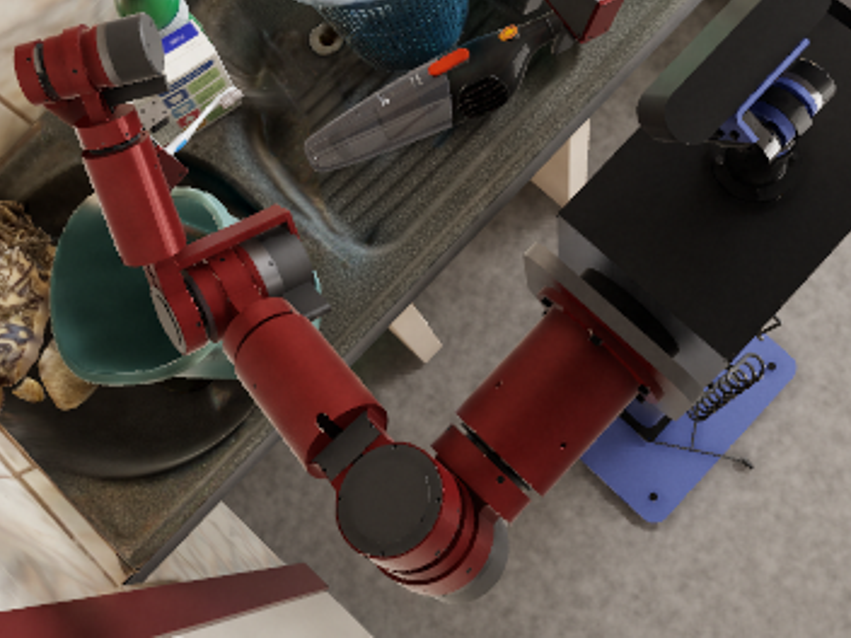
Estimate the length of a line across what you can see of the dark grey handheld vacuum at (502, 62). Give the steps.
Physical size ~ 8.4 cm
Edge pixels: (489, 33), (515, 91)
Size in the image = sqrt((515 - 489)**2 + (91 - 33)**2) = 64 px
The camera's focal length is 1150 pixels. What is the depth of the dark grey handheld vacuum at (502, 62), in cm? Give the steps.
Distance from the camera = focal length * physical size / size in the image = 1150 * 8.4 / 64 = 150.9 cm
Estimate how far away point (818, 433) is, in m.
2.168
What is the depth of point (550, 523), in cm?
219.4
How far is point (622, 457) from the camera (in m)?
2.188
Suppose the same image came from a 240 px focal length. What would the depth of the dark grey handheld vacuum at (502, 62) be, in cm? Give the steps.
Distance from the camera = focal length * physical size / size in the image = 240 * 8.4 / 64 = 31.5 cm
